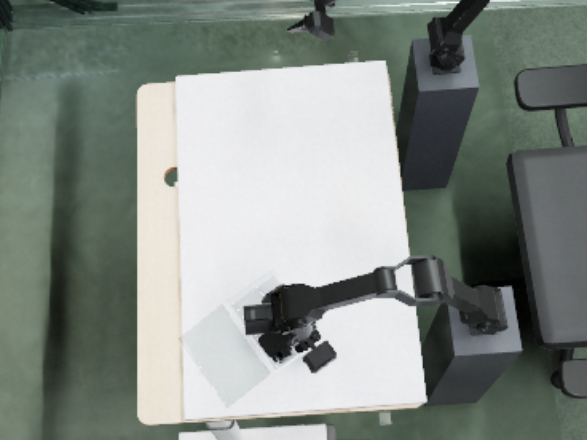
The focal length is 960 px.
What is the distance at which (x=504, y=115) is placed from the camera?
2884mm

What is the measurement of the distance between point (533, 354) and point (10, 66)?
5.883ft

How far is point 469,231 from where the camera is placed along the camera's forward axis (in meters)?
2.764

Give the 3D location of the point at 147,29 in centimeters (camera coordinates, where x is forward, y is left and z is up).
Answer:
(302.3, 46.2, 60.3)

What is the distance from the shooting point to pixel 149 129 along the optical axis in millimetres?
2233

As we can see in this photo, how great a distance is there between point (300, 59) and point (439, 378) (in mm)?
1159

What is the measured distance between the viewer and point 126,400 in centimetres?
263.0

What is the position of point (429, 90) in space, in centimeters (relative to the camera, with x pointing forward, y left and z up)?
(223.0, -31.6, 30.2)

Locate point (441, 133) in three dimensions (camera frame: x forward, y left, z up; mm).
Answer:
(2452, -375, 222)

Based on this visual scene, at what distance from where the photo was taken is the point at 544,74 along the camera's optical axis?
229.9 centimetres

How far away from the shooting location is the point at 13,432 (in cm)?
261.0

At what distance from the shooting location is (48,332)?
2.701m

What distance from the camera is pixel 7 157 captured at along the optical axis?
288.8 centimetres

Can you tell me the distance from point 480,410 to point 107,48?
156.1 cm

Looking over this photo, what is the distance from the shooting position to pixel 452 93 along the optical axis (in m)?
2.250

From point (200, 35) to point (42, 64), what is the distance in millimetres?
503

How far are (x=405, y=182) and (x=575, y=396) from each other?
0.892 m
